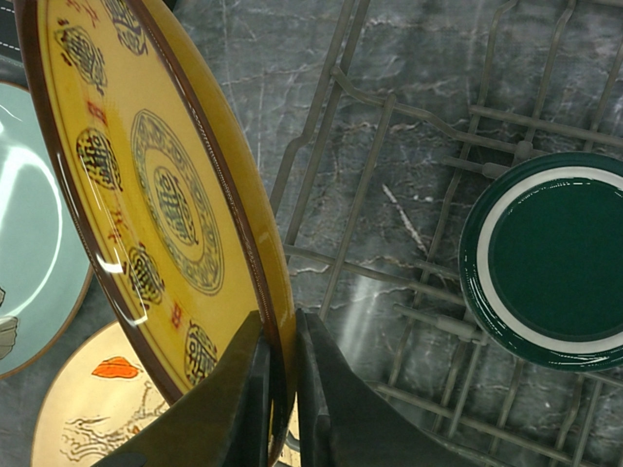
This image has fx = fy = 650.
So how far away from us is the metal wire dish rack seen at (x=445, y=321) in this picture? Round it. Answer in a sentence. From the lens, the metal wire dish rack seen at (x=445, y=321) is about 33 cm away.
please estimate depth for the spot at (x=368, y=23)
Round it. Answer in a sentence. Seen from the camera, the spot at (x=368, y=23) lies at a depth of 37 cm.
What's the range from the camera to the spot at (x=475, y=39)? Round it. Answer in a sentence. By my estimate, the spot at (x=475, y=39) is 35 cm from the camera.
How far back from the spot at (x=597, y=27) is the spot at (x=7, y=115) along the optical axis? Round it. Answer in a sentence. The extra depth of the spot at (x=7, y=115) over the spot at (x=597, y=27) is 9 cm.
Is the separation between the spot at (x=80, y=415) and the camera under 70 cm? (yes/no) yes
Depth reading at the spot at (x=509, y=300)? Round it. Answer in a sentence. The image puts the spot at (x=509, y=300) at a depth of 24 cm.
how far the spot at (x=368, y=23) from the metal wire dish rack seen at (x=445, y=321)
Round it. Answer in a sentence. The distance separating the spot at (x=368, y=23) and the metal wire dish rack seen at (x=445, y=321) is roughly 18 cm.
